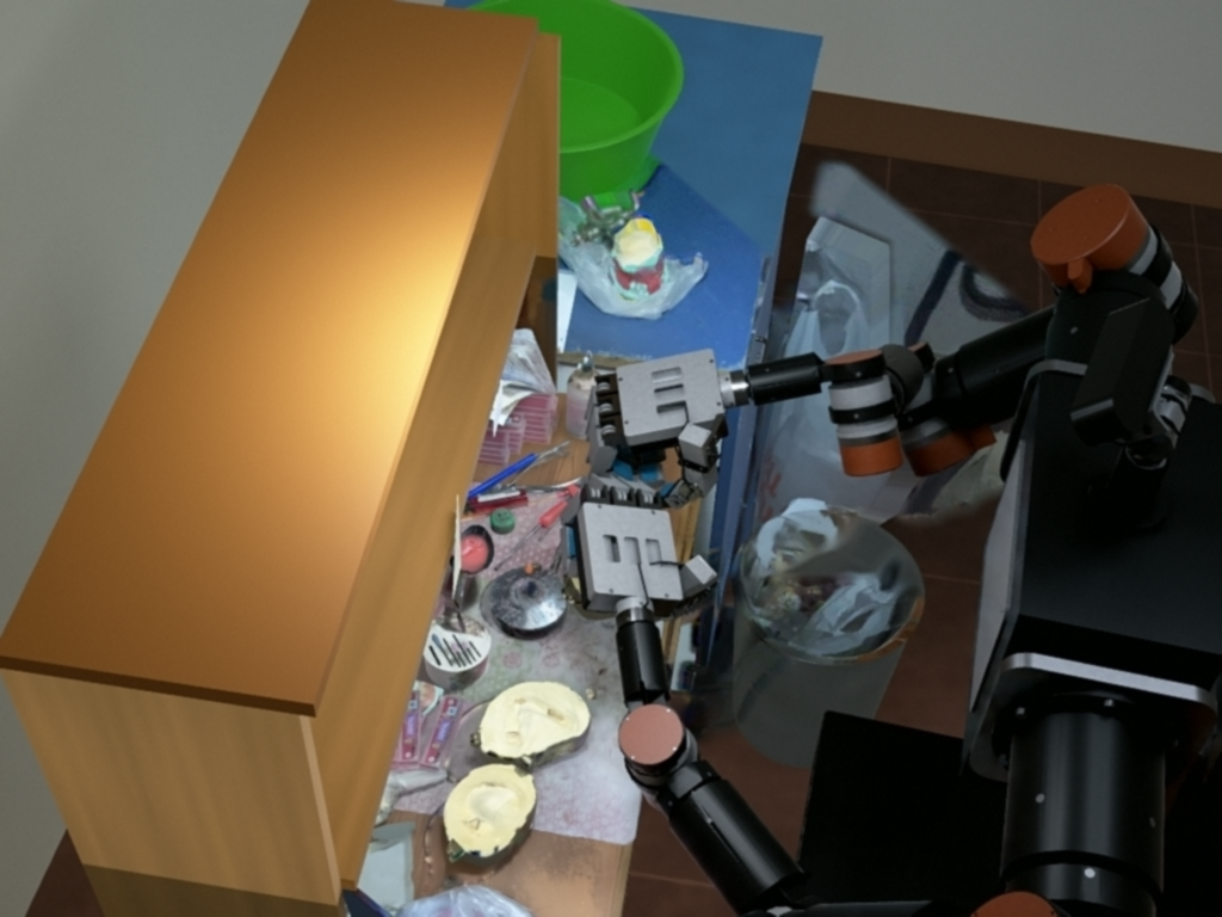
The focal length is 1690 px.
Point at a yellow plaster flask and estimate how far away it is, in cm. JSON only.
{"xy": [541, 733], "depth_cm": 185.1}
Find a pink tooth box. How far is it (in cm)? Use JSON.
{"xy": [433, 757], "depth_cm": 185.0}
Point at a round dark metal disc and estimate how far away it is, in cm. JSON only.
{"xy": [516, 592], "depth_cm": 198.3}
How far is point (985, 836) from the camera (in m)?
2.249
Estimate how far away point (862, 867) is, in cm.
221.4
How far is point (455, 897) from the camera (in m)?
1.744
